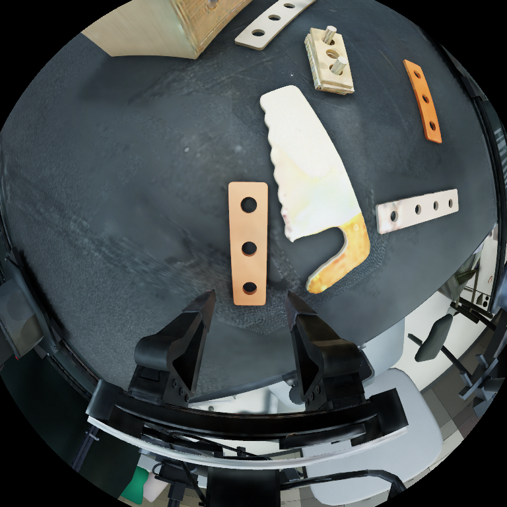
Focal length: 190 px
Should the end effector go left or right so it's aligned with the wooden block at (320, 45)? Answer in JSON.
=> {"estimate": "right"}
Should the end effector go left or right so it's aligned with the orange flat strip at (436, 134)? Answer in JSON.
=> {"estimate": "right"}
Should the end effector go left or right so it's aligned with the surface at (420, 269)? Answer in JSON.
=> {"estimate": "right"}
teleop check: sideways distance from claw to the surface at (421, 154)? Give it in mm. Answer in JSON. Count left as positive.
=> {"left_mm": -184}
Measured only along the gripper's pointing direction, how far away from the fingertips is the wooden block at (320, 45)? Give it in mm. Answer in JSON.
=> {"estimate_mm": 44}
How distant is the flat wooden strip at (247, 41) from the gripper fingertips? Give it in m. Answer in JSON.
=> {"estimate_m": 0.235}
